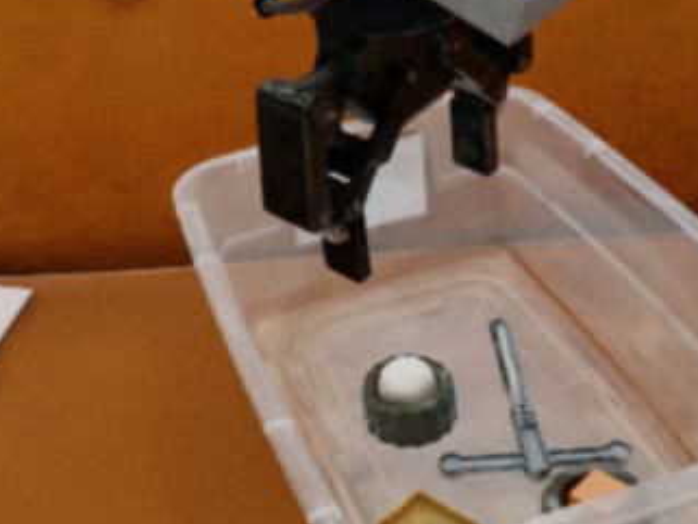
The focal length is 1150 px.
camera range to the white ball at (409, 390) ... 0.730 m.
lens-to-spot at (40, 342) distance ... 0.885 m.
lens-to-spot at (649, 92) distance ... 0.874 m.
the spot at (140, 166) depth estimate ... 0.941 m.
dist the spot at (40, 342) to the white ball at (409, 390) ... 0.320 m.
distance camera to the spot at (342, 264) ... 0.499 m.
